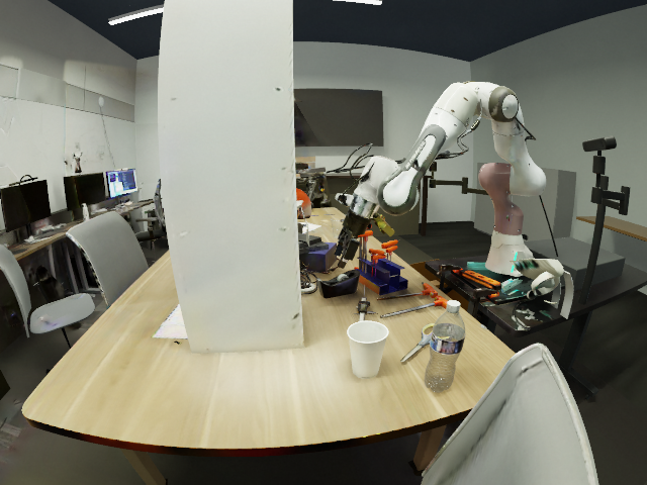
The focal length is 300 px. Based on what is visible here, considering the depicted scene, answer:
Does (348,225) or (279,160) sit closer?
(279,160)

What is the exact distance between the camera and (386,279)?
40.13 inches

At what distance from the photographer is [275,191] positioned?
615mm

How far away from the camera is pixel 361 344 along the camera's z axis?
1.860ft

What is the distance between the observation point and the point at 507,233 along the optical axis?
2.983 feet

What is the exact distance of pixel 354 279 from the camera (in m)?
1.01

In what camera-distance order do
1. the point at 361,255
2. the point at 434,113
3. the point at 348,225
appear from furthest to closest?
the point at 361,255 > the point at 348,225 > the point at 434,113

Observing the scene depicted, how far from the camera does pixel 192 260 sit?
62.5 cm

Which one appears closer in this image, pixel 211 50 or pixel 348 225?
pixel 211 50

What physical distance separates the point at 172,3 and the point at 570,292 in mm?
1281

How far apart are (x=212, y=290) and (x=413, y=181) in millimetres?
538

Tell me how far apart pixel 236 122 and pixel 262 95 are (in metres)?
0.08

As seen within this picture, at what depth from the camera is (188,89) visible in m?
0.53

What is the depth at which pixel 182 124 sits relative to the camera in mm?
546

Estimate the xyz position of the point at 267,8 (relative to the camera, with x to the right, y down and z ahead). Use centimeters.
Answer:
(-12.1, -50.4, 50.1)

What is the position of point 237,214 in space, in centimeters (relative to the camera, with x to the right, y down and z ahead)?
(-18.3, -5.9, 61.5)

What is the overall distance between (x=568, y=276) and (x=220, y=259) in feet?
3.01

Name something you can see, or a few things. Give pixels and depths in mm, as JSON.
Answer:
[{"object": "white curved gadget", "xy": [550, 270], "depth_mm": 671}, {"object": "white paper cup", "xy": [367, 340], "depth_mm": 648}, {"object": "tall white panel", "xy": [257, 308], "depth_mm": 678}, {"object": "clear plastic bottle", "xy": [443, 350], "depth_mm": 504}, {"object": "black holder", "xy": [333, 291], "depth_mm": 997}, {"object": "blue hex key stand", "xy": [382, 279], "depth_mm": 1043}]
